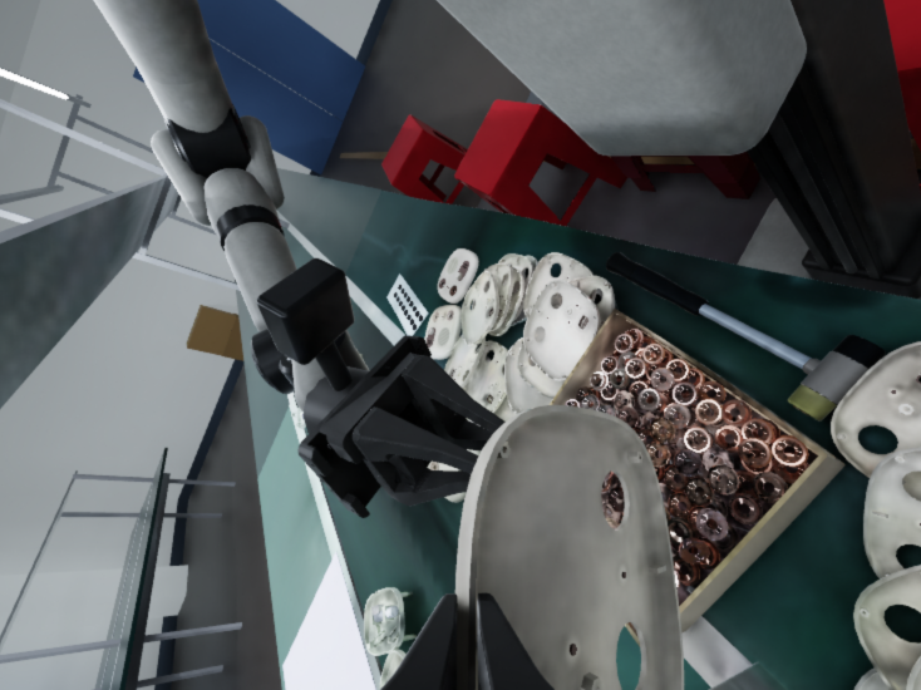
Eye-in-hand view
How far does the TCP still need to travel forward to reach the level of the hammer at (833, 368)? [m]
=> roughly 0.213 metres
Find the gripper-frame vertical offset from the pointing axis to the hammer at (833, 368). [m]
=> up by 0.016 metres
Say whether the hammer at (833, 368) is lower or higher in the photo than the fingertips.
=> higher
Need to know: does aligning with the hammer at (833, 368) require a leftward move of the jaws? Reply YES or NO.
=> NO
